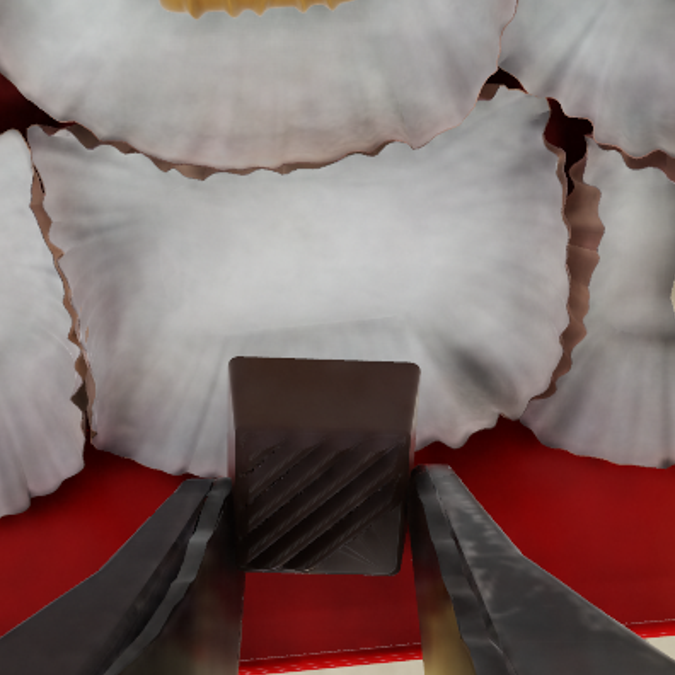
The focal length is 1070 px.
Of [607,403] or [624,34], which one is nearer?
[624,34]

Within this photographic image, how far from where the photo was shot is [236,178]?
18.5 centimetres

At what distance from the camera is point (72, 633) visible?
0.092 m

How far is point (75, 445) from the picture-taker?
19.6 centimetres

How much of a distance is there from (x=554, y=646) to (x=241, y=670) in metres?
0.087

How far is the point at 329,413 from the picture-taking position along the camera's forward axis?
135 mm

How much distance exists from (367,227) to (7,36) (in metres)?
0.069

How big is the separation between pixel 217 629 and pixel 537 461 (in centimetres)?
8.9

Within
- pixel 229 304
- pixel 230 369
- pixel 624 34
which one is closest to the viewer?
pixel 230 369

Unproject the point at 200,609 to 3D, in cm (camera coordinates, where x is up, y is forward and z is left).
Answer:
(-2.7, 10.9, 1.4)

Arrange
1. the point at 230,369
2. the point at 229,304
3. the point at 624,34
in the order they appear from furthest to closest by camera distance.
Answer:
1. the point at 229,304
2. the point at 624,34
3. the point at 230,369

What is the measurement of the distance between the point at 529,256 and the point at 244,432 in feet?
0.248

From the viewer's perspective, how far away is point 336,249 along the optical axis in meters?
0.194

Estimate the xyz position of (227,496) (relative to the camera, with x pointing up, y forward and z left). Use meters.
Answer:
(-0.020, 0.137, 0.014)

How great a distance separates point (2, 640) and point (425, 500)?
0.051 m

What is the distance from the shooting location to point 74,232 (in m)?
0.179

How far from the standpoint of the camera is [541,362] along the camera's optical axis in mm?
191

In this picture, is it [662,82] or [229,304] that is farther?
[229,304]

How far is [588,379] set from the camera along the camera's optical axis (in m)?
0.205

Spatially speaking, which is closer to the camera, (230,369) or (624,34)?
(230,369)

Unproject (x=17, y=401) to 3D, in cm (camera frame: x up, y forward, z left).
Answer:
(-1.2, 20.2, 6.0)

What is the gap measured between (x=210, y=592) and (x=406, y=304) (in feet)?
0.307

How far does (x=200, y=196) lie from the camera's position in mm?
187
